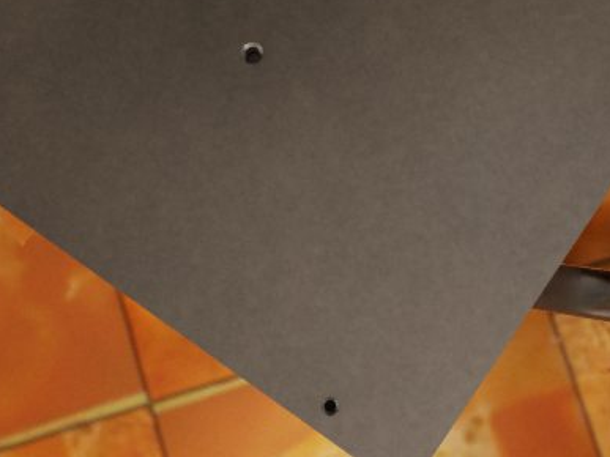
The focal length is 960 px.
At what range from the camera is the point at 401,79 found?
54.2 centimetres

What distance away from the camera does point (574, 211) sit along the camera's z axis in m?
0.526

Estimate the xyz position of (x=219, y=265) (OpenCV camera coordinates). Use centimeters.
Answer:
(-4.7, 2.0, 52.7)

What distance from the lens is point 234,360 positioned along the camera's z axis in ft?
1.697

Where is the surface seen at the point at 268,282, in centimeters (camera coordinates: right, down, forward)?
(-2.0, 3.0, 52.4)

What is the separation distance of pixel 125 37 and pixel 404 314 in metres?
0.223

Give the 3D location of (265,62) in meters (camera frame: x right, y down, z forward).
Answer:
(-0.022, -0.094, 0.546)

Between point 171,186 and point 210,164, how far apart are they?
2.5 centimetres

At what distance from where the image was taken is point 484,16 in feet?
1.796

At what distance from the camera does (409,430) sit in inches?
19.99

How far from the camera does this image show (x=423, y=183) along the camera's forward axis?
53.1 centimetres

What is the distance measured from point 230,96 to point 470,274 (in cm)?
16.7

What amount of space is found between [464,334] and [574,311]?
1.204 feet

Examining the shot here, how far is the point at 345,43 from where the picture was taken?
1.794 feet

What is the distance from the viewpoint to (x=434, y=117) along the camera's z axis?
53.8cm

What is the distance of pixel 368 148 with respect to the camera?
536mm

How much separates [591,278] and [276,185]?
42.3cm

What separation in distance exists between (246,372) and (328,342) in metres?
0.047
